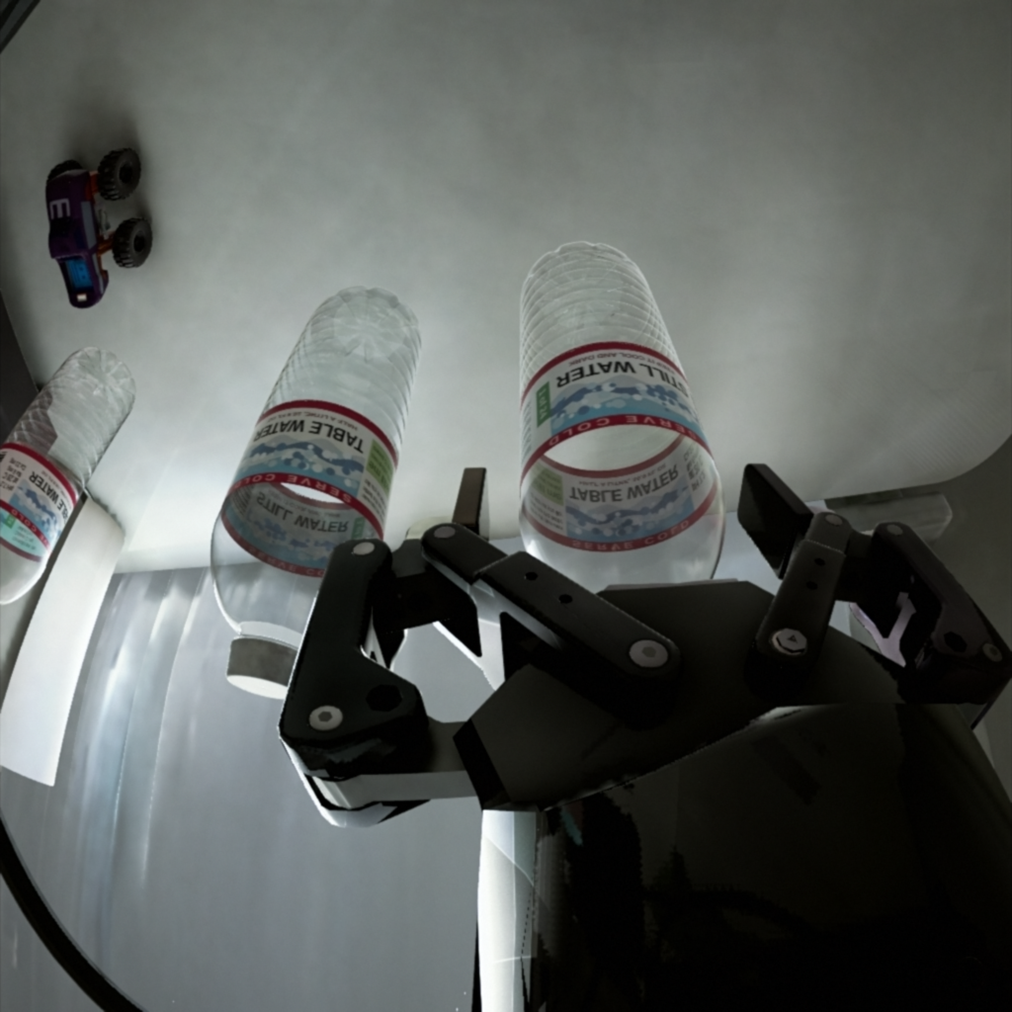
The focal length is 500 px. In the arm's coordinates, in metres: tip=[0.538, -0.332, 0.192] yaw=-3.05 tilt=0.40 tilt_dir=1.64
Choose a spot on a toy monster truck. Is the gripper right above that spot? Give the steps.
Toy monster truck: pixel (71, 210)
Where the gripper would land: (580, 300)
Offset right in the image ≈ -0.236 m
Offset up in the image ≈ 0.109 m
Image right, in the arm's axes = (cos(yaw), sin(yaw)) = (cos(-3.05), sin(-3.05)) = (-0.996, -0.091)
Image up, in the arm's axes = (-sin(yaw), cos(yaw)) = (0.091, -0.996)
Move = offset right * image right + offset up * image up = -0.236 * (-0.996, -0.091) + 0.109 * (0.091, -0.996) = (0.245, -0.087) m
Target = tip + move = (0.538, -0.332) + (0.245, -0.087) = (0.783, -0.419) m
Distance to move = sqrt(0.245^2 + (-0.087)^2) = 0.260 m
Lined up (within 0.02 m)? 0.260 >= 0.02, so no
